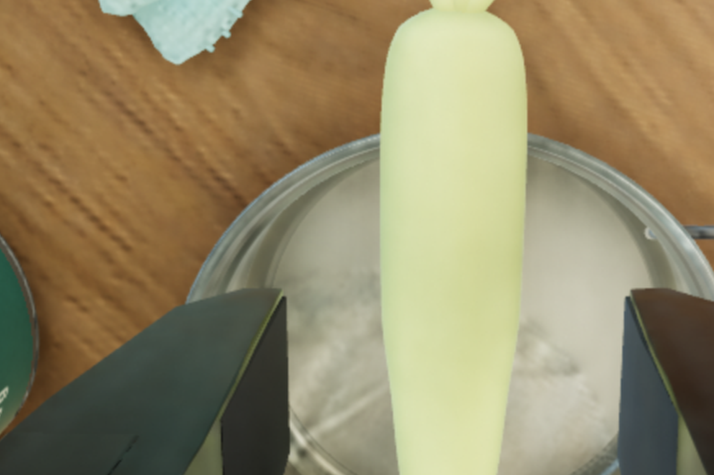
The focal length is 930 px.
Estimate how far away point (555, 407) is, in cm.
19.2
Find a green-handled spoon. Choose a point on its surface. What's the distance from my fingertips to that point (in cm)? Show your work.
Where the fingertips would meet: pixel (455, 376), depth ≈ 11.4 cm
Green-handled spoon: pixel (428, 267), depth ≈ 13.8 cm
Ahead = object depth - fingertip depth = 13.8 - 11.4 = 2.4 cm
Right of the fingertips ≈ -0.5 cm
Down from the fingertips ≈ -1.0 cm
Total distance = √(ahead² + right² + down²) = √(2.4² + (-0.5)² + (-1.0)²) = 2.6 cm
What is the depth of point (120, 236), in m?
0.187
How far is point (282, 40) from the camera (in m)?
0.178
